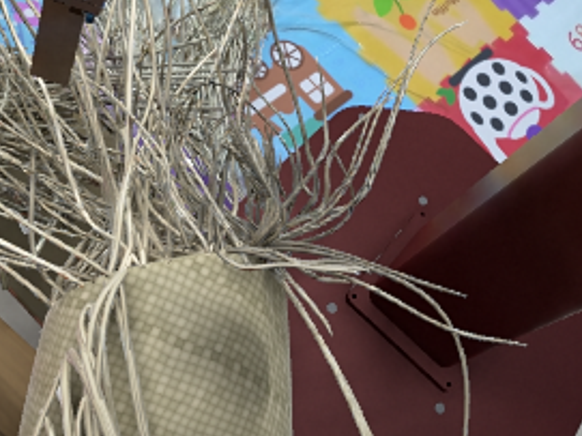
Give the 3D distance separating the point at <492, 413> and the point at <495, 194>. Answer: 37.5 centimeters
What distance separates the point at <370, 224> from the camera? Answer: 94.5 centimeters
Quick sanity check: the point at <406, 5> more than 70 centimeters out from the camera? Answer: yes
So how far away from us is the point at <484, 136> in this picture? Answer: 148.1 centimeters
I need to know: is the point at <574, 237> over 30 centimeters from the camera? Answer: yes
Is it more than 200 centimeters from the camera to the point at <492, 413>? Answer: no
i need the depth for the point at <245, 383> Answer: 50.7 centimeters
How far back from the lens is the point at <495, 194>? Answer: 63.7 centimeters
